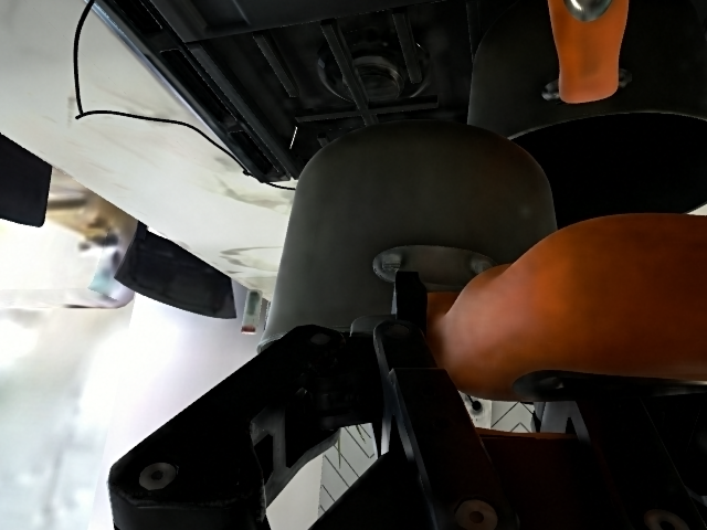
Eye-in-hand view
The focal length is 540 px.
Q: Figure out whether the cast iron grate at (346, 56) lies left or right of the hand. Answer in a sentence.
A: Relative to the gripper, the cast iron grate at (346, 56) is on the left.
Q: Would the hand remain short of the cast iron grate at (346, 56) following a 30 cm forward move along its axis?
A: yes
Q: Is the cast iron grate at (346, 56) higher or lower than the gripper's aim point in the wrist camera, and by what distance in cm? Round it. Answer in a sentence.
A: The up/down move of the end effector in its own frame that lines it up with the cast iron grate at (346, 56) is 7 cm up.
